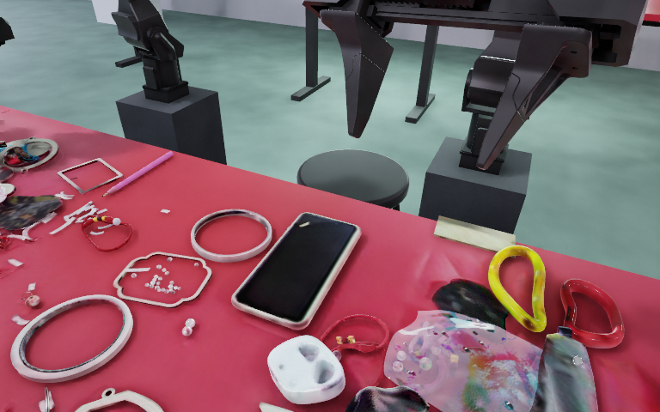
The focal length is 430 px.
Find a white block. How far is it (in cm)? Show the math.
Pixel: (309, 371)
Edges: (290, 339), (321, 401)
Span in pixels = sqrt((321 - 290)^2 + (401 - 339)^2) = 69 px
True span ≈ 5.4 cm
Depth = focal length * true span / span in pixels = 430 * 5.4 / 69 = 33.7 cm
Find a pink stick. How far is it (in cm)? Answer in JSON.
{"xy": [110, 191], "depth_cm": 55.5}
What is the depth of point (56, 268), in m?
0.441
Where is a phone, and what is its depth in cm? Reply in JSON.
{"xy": [311, 239], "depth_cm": 47.3}
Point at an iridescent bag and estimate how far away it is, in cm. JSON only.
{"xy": [468, 375], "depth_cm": 33.3}
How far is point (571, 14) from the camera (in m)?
0.194
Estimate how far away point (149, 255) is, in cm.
45.6
